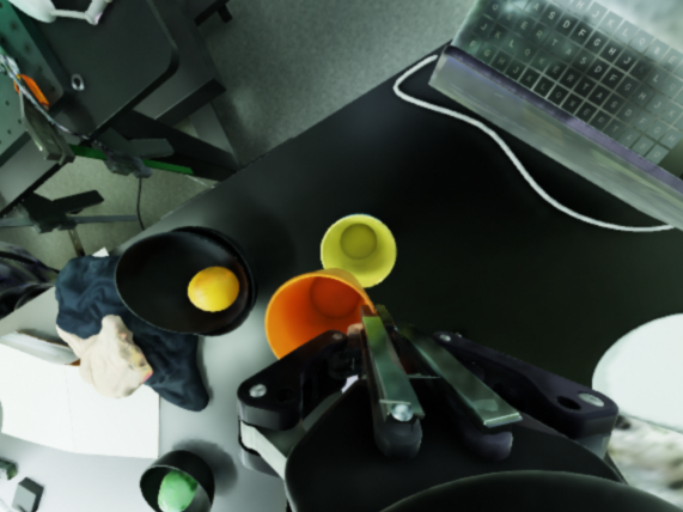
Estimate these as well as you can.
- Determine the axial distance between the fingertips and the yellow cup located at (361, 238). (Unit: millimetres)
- about 156 millimetres
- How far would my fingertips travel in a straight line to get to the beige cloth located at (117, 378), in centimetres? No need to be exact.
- about 42 centimetres
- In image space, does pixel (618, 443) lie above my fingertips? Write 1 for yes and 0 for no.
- 0
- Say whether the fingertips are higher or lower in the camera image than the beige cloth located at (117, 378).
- higher
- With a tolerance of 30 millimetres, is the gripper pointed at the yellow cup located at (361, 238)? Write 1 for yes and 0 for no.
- 0
